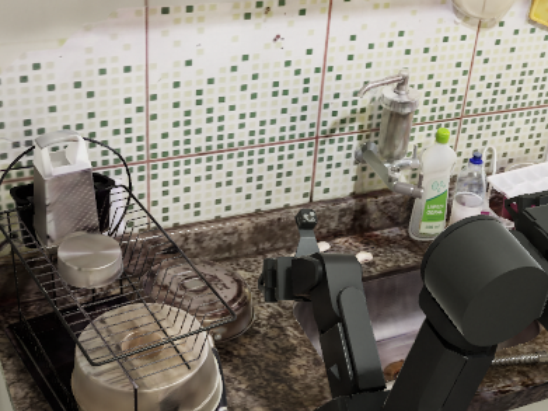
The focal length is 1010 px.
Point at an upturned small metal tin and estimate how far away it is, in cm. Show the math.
Location: (98, 260)
Edge pixels: (57, 260), (121, 260)
Size in pixels = 121 - 57 = 64 px
True size ≈ 8.9 cm
Depth = focal length × true size / size in pixels = 1010 × 8.9 / 64 = 140.5 cm
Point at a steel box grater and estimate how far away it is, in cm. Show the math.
Location: (53, 191)
Edge pixels: (54, 132), (67, 238)
Size in pixels = √((67 - 54)² + (238 - 132)²) = 107 px
True size ≈ 16.3 cm
Depth = focal length × true size / size in pixels = 1010 × 16.3 / 107 = 153.9 cm
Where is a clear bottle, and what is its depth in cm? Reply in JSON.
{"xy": [468, 202], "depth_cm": 191.4}
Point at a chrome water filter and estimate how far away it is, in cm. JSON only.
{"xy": [387, 146], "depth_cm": 182.4}
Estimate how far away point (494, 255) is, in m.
1.135
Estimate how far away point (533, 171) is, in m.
2.035
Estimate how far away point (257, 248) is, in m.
1.893
